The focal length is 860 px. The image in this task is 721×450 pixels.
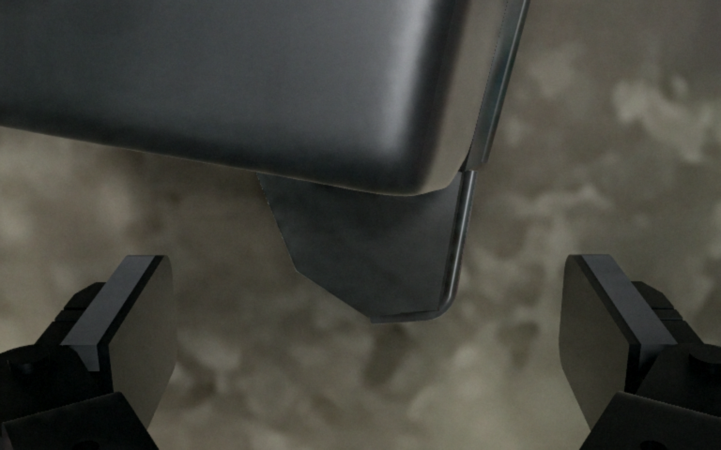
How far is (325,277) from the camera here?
0.226m

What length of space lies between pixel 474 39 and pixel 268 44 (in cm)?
3.8

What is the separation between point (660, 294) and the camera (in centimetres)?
14.1

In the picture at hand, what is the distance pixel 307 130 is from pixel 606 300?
51mm

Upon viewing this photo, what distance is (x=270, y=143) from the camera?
12.4 centimetres

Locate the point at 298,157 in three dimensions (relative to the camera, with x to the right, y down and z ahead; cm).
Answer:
(-0.9, -1.0, 12.5)

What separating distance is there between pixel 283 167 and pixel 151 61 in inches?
0.95

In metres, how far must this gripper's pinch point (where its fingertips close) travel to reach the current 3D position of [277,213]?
0.073

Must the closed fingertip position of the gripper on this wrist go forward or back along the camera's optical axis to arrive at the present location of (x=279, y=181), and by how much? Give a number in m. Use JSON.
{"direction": "forward", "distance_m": 0.064}

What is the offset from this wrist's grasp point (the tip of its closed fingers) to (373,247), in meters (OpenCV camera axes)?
(0.002, -0.008, 0.064)

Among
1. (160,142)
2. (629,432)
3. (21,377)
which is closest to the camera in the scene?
(629,432)

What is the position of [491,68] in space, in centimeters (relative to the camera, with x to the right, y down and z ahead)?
(3.0, -3.6, 20.0)

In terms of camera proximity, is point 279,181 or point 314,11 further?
point 279,181

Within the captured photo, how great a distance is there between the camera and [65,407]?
0.295 feet

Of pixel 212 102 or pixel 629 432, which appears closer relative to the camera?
pixel 629 432

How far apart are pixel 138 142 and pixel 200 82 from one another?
0.014 metres

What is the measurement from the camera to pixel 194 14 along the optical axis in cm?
12.0

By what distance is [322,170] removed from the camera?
0.125 m

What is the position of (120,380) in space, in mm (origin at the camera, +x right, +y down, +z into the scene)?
(-34, 22, 122)

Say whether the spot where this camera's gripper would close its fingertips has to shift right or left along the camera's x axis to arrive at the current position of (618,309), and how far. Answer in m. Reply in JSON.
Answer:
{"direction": "right", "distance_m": 0.036}

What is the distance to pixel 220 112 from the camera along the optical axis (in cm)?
12.4

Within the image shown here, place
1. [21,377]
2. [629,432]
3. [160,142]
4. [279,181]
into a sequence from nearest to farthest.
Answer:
[629,432] → [21,377] → [160,142] → [279,181]

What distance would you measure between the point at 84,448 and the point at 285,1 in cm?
6.5

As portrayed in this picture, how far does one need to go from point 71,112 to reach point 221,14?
0.027 metres

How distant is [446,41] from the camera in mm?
118

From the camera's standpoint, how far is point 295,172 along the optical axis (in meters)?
0.126
